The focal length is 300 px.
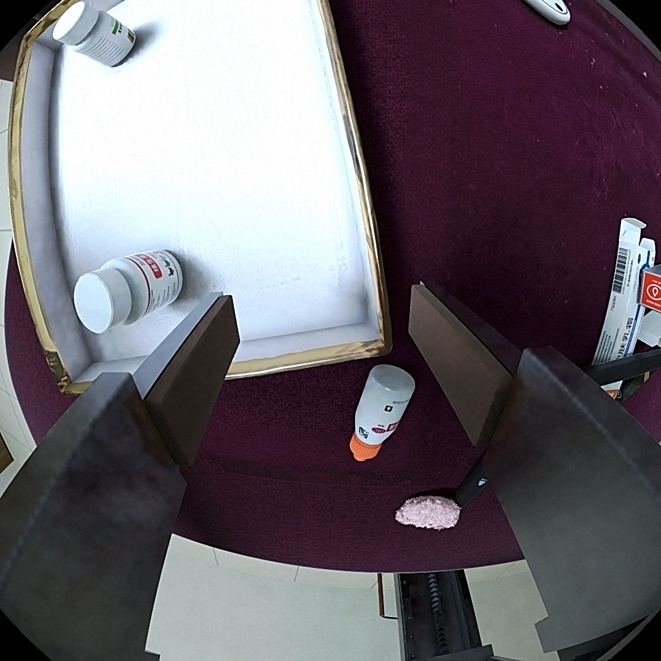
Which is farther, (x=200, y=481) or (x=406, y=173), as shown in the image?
(x=200, y=481)

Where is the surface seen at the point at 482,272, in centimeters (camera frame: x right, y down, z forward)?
(9.1, -3.5, 16.1)

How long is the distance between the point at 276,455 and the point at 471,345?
202 mm

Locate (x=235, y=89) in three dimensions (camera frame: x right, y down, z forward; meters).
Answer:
(-0.055, -0.139, 0.126)

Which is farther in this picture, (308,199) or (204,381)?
(308,199)

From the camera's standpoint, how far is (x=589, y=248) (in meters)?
0.15

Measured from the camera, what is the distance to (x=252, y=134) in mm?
137

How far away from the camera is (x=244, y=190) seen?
148mm

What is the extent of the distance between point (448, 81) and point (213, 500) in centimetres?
38.2

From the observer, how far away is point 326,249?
0.520ft

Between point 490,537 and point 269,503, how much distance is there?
262mm

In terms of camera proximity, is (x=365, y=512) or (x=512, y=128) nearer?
(x=512, y=128)

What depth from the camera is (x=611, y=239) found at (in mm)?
144

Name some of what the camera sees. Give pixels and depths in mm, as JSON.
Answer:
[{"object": "pink plush charm", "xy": [436, 512], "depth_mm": 201}, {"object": "white pill bottle", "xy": [159, 280], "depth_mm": 140}]

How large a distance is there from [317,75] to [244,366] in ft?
0.54

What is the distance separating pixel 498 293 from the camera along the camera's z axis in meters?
0.16

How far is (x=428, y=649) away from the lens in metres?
0.29

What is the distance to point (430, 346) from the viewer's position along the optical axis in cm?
6.9
